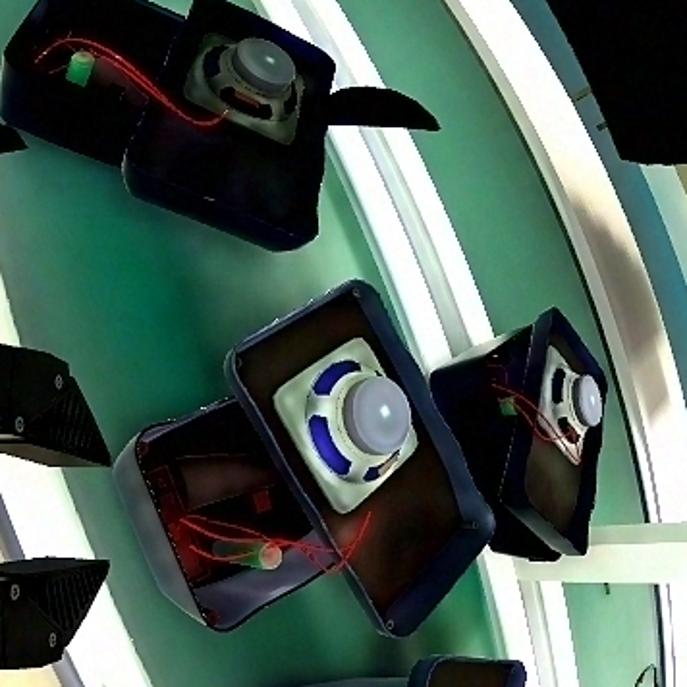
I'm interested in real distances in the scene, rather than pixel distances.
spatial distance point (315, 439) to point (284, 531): 12.8 centimetres
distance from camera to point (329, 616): 43.8 centimetres
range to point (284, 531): 43.1 centimetres
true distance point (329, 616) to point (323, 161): 38.9 centimetres
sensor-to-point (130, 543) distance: 35.3 centimetres
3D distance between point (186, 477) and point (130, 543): 6.7 centimetres
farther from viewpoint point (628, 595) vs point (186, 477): point (628, 595)
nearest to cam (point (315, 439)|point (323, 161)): point (315, 439)
